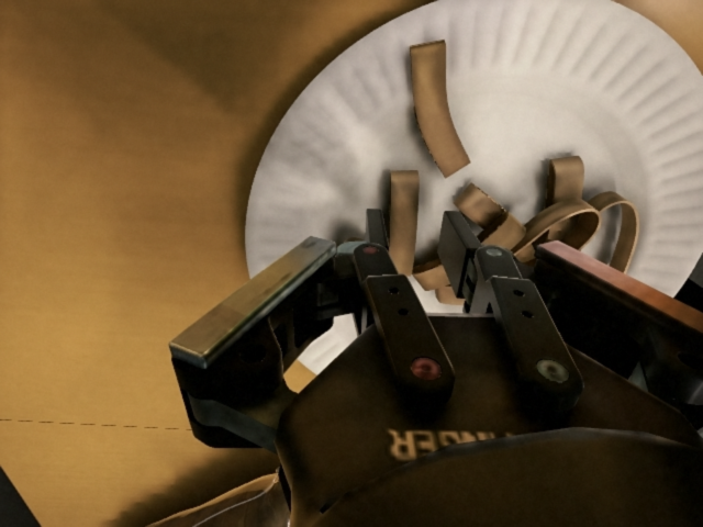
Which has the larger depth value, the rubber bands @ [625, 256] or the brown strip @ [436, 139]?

the rubber bands

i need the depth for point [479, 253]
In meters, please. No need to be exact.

0.12 m

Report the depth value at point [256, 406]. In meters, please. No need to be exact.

0.08 m

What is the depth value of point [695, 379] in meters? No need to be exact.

0.08 m

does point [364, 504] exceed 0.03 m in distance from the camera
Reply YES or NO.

YES

